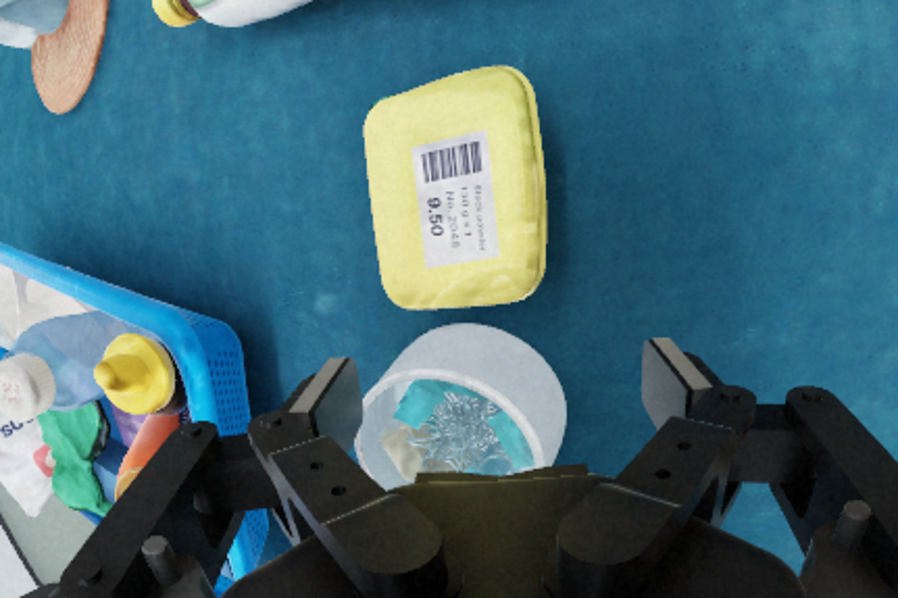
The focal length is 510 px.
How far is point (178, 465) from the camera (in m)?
0.08
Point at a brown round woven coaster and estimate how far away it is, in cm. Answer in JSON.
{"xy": [57, 71], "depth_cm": 33.4}
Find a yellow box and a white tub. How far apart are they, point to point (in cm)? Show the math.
Yellow box: pixel (436, 140), depth ≈ 19.8 cm
White tub: pixel (467, 342), depth ≈ 25.3 cm
Gap in the image plane ≈ 8.9 cm
Depth gap = 25.3 - 19.8 = 5.5 cm
Straight-line distance = sqrt(gap in the image plane^2 + depth gap^2) = sqrt(8.9^2 + 5.5^2) = 10.5 cm
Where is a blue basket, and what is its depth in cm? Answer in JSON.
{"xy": [188, 336], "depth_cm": 24.3}
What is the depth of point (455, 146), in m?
0.20
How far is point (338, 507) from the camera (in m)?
0.07
